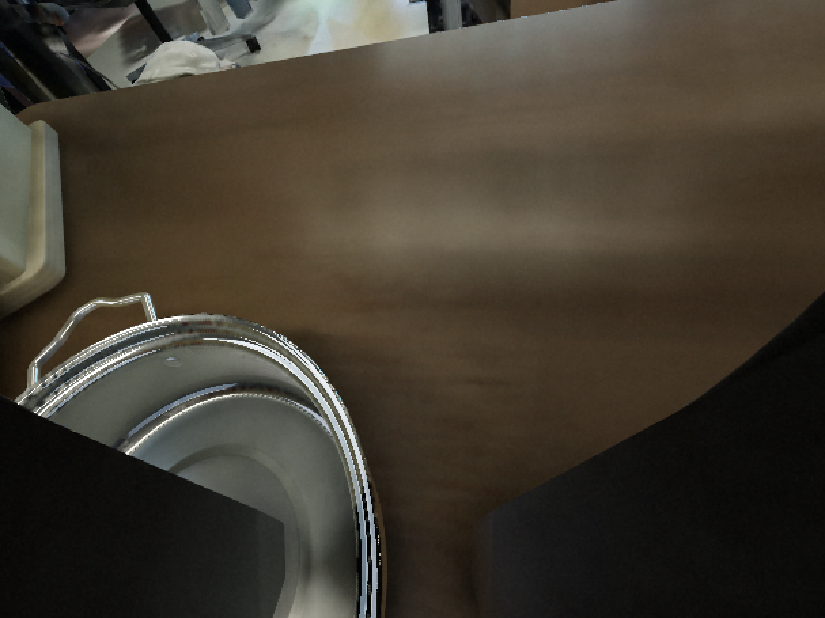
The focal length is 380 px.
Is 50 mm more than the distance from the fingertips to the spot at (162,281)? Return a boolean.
False

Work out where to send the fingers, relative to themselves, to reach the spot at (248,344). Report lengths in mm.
30 mm left / 36 mm up / 15 mm forward

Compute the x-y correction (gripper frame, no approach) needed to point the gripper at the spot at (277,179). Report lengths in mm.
45 mm left / 87 mm up

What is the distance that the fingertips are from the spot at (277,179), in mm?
136 mm

